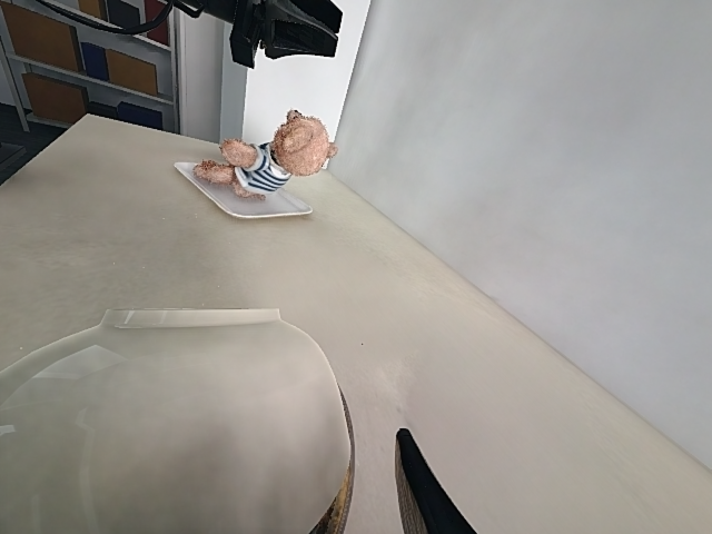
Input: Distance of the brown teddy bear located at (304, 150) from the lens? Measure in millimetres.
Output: I'd say 414 millimetres.
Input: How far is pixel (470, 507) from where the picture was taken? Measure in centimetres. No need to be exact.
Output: Estimated at 18 centimetres.
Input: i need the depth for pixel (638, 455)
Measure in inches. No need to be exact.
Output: Somewhere near 11 inches.
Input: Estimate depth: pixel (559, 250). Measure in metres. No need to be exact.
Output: Approximately 0.42 metres.
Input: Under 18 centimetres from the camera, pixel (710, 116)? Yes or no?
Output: No.
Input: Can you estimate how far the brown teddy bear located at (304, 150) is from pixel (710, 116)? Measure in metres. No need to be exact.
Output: That's roughly 0.55 metres.
